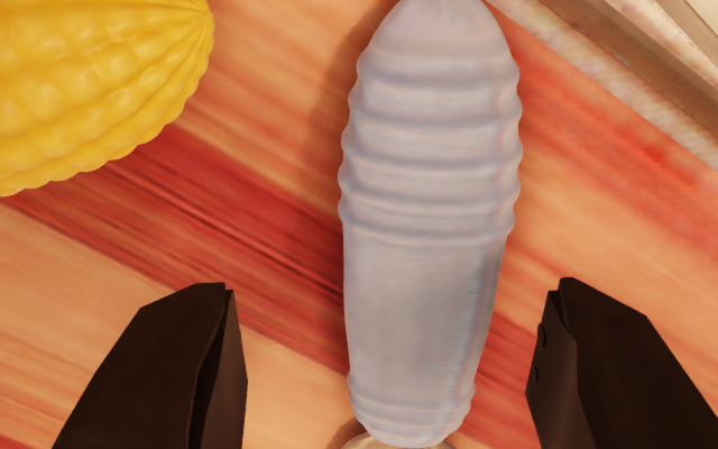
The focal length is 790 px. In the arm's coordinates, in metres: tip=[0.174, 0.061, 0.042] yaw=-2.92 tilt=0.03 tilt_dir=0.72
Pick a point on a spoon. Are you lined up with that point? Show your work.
Spoon: at (425, 211)
Spot straight below the gripper: (391, 307)
Gap right in the image ~ 0.004 m
Gap up in the image ~ 0.017 m
Image right, in the arm's axes = (cos(yaw), sin(yaw)) = (cos(-2.92), sin(-2.92)) = (-0.976, -0.220)
Image up, in the arm's axes = (-sin(yaw), cos(yaw)) = (0.220, -0.976)
Move = gap right * image right + gap up * image up = 0.004 * (-0.976, -0.220) + 0.017 * (0.220, -0.976) = (0.000, -0.017) m
New position = tip + move = (0.174, 0.061) + (0.000, -0.017) = (0.174, 0.044) m
Distance to move = sqrt(0.000**2 + (-0.017)**2) = 0.017 m
Lined up (within 0.02 m)? 0.017 < 0.02, so yes
